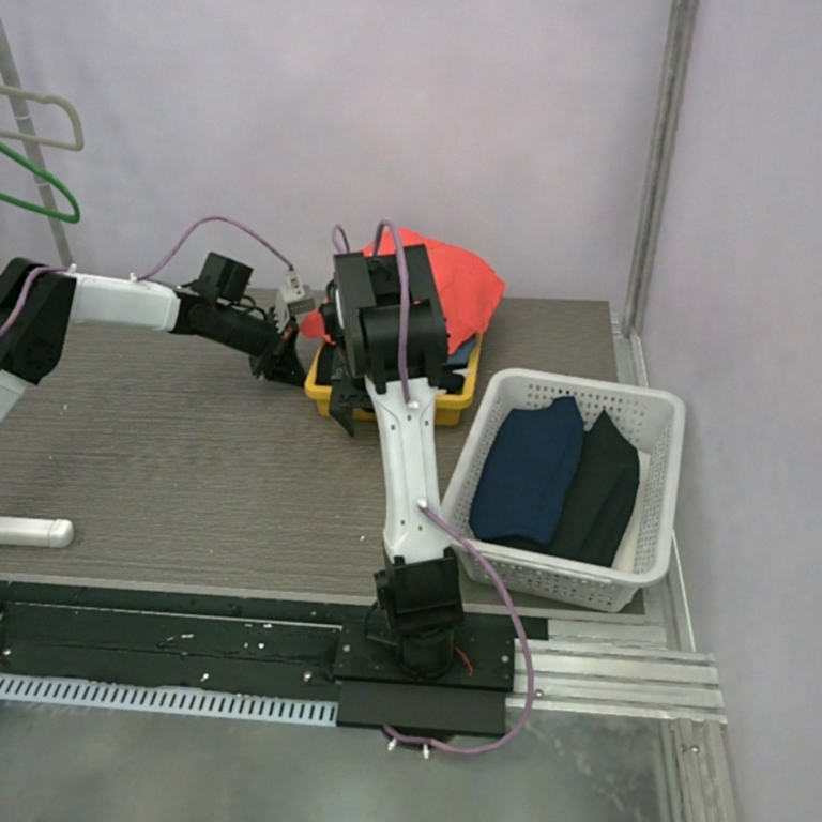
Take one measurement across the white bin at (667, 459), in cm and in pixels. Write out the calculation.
Real span ≈ 26.5 cm
Opposite edges: (453, 473), (675, 507)
Span in pixels = sqrt((675 - 453)^2 + (507 - 473)^2) = 225 px
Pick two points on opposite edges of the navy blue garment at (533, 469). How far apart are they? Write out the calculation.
Real span ≈ 11.6 cm
Opposite edges: (486, 454), (570, 482)
Span in pixels = sqrt((570 - 486)^2 + (482 - 454)^2) = 89 px
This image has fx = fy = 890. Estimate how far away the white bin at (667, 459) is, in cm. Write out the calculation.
Distance from the camera = focal length * real span / span in pixels = 890 * 26.5 / 225 = 104.8 cm
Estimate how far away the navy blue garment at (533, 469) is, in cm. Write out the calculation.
Distance from the camera = focal length * real span / span in pixels = 890 * 11.6 / 89 = 116.0 cm
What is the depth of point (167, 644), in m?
1.03
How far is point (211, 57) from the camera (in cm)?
139.4
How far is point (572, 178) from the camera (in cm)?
145.9
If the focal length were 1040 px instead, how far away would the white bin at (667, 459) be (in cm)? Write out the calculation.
Distance from the camera = focal length * real span / span in pixels = 1040 * 26.5 / 225 = 122.5 cm
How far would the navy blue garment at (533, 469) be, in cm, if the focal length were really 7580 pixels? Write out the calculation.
Distance from the camera = focal length * real span / span in pixels = 7580 * 11.6 / 89 = 988.0 cm
